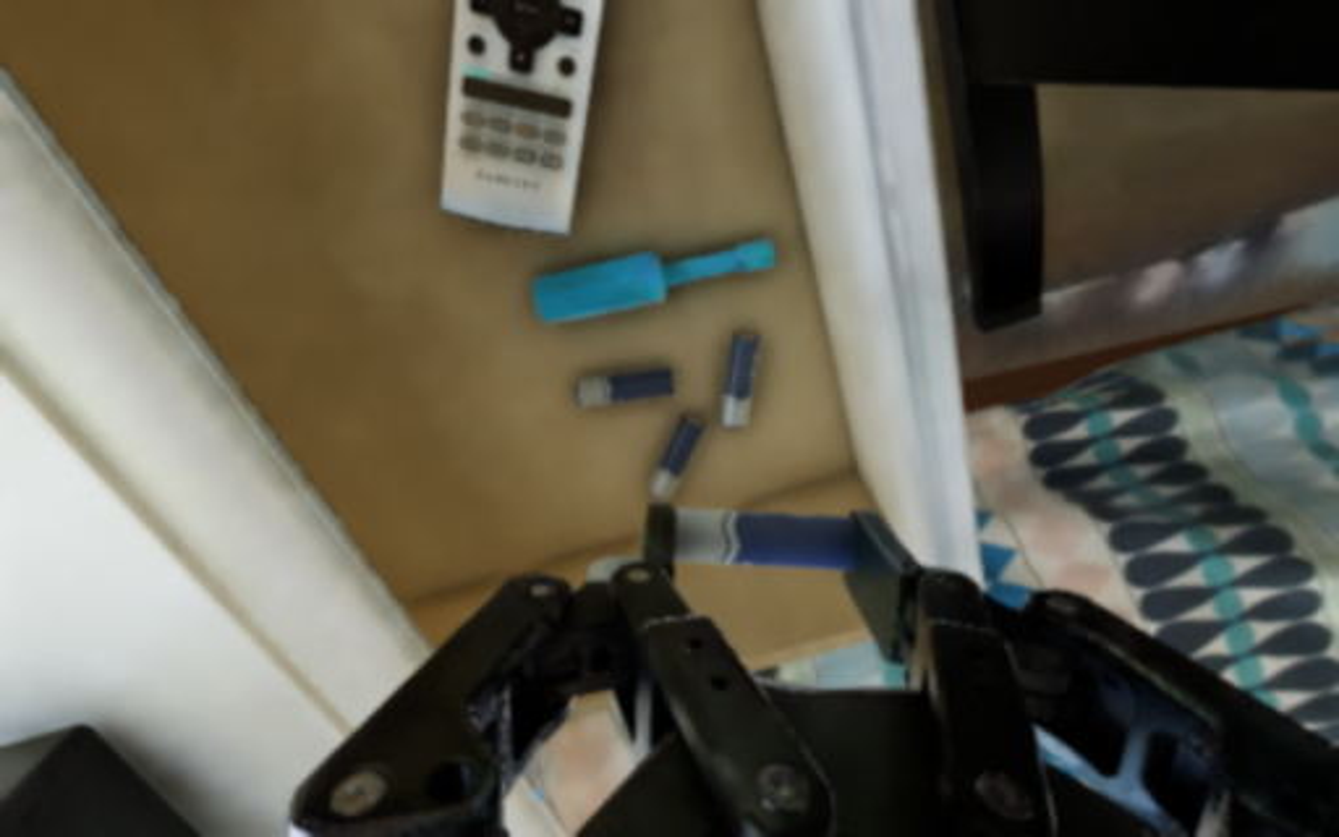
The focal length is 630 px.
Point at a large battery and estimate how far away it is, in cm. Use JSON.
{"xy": [788, 550], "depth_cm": 16.1}
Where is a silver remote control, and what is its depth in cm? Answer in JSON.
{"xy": [521, 184], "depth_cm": 24.4}
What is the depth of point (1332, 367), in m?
0.421
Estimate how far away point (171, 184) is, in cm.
26.7
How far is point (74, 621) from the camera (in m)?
0.156
